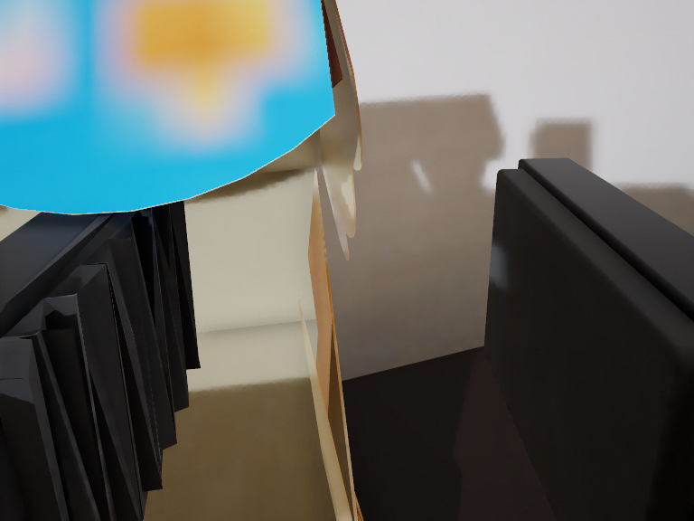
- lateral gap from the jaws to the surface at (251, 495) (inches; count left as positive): +1
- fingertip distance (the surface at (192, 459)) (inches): 5
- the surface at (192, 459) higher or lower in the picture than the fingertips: lower
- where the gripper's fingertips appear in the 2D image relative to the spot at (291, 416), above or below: above
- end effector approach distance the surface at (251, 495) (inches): 3
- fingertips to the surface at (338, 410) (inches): 5
